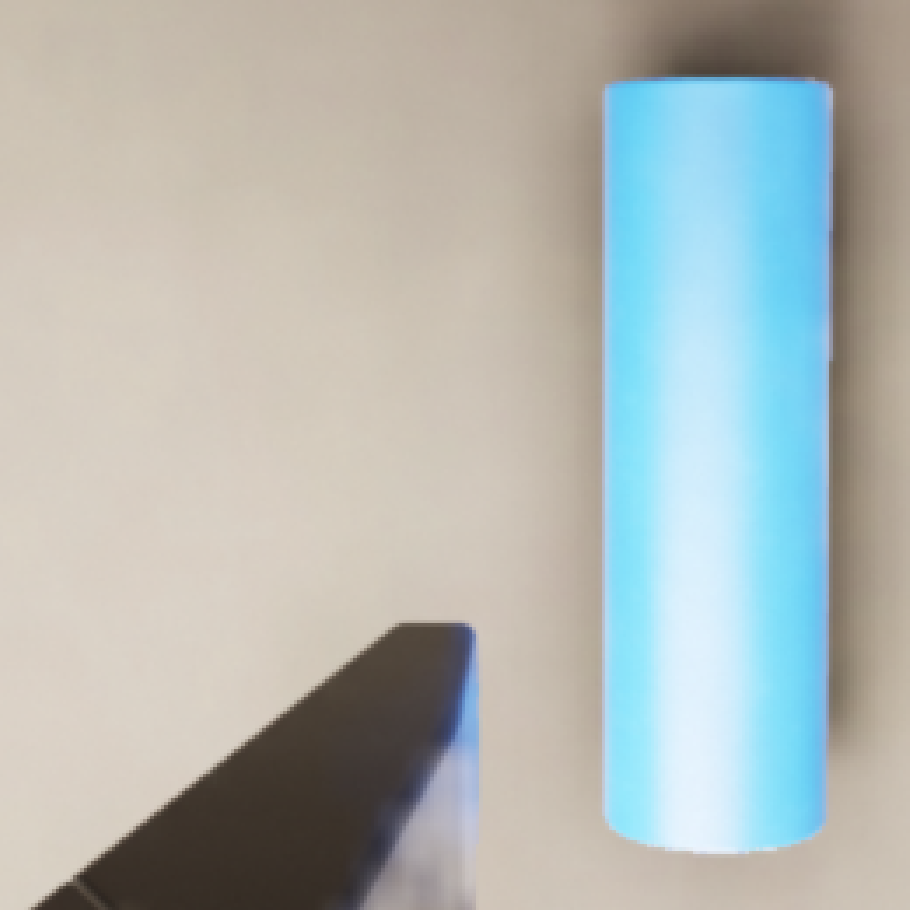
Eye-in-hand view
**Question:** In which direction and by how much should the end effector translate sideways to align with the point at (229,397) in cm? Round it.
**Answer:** 3 cm left

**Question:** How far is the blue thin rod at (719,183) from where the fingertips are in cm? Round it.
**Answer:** Around 4 cm

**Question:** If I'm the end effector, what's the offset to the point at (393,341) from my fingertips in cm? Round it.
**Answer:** 2 cm left, then 1 cm up, then 4 cm forward

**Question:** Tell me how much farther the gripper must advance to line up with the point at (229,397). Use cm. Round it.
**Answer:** Around 4 cm

